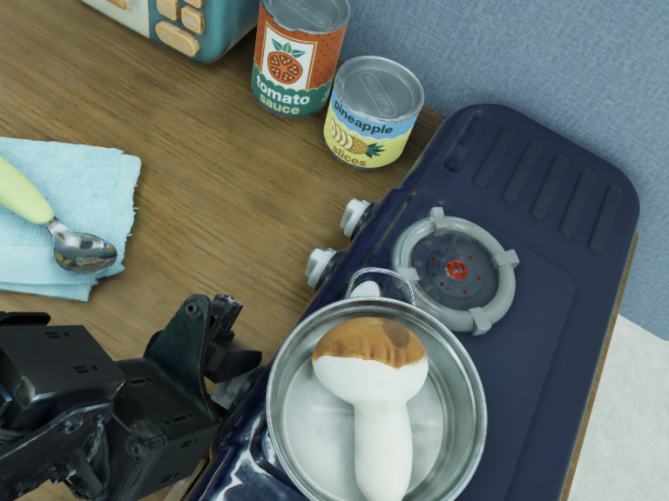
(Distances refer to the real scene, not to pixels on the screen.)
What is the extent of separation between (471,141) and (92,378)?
0.313 meters

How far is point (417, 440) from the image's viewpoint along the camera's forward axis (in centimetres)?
26.2

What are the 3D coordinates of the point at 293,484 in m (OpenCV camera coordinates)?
(-0.019, 0.112, 0.257)

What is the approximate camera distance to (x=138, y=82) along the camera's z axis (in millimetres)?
429

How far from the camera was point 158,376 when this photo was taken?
0.232 metres

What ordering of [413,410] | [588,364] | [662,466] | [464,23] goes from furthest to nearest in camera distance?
[662,466], [464,23], [588,364], [413,410]

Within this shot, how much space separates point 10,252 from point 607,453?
111.9cm

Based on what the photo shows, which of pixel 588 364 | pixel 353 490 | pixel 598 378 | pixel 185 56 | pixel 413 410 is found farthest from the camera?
pixel 185 56

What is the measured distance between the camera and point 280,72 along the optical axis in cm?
40.1

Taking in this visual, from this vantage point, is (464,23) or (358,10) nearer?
(464,23)

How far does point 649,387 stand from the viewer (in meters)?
1.154

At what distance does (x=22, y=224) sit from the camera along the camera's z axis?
343 mm

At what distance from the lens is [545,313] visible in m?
0.329

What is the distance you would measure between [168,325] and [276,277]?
129mm

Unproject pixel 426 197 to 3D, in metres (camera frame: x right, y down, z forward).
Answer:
(0.062, -0.036, 0.360)

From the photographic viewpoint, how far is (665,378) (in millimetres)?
1172

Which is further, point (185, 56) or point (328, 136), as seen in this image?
point (185, 56)

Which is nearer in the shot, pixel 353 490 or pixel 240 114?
pixel 353 490

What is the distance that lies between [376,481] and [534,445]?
0.355 feet

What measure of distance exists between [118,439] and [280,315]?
0.167 m

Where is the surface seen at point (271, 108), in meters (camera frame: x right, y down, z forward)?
(-0.050, -0.114, 0.433)

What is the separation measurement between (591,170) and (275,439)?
0.326m

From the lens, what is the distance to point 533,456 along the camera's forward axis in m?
0.284
